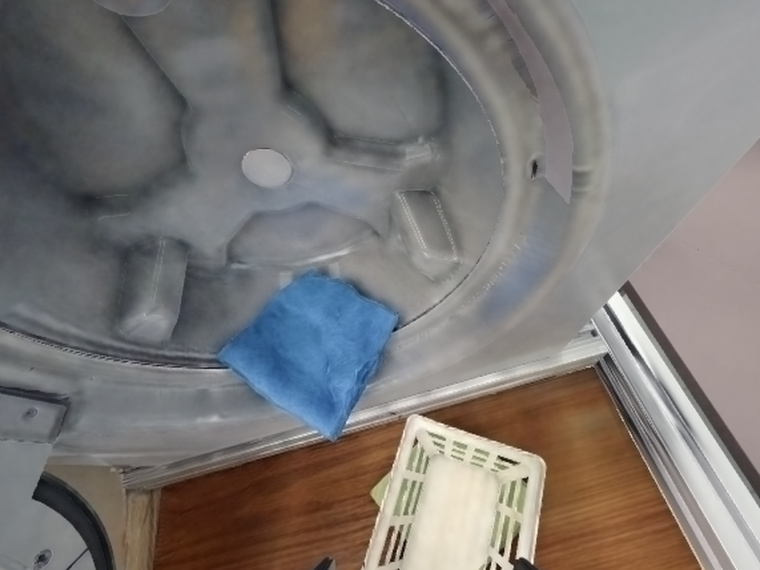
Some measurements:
[request] What's the horizontal offset of the blue cloth near column 321, row 330 from the tool tip in this view? Tell me briefly.
[reply] 3 inches left, more or less.
[request] What's the horizontal offset of point column 284, row 381 from the tool tip in this view? Tell me briefly.
[reply] 4 inches left, more or less.
[request] What's the horizontal offset of point column 230, row 49 from the tool tip in this view? Tell me briefly.
[reply] 3 inches left, more or less.
[request] What's the horizontal offset of point column 614, row 505 from the tool tip in this view? Tell me briefly.
[reply] 7 inches right, more or less.
[request] Quick one: fingertip distance to the cream plastic basket near column 457, row 536? Tell me briefly.
[reply] About 8 inches from the cream plastic basket near column 457, row 536.
[request] How far forward, along the gripper's axis, is the blue cloth near column 321, row 330 from the tips of the jaws? Tell me briefly.
[reply] Estimated 7 inches.
[request] How much further along its pointing direction must the tool tip go to reach the level of point column 614, row 505? Tell me briefly.
[reply] Estimated 5 inches.
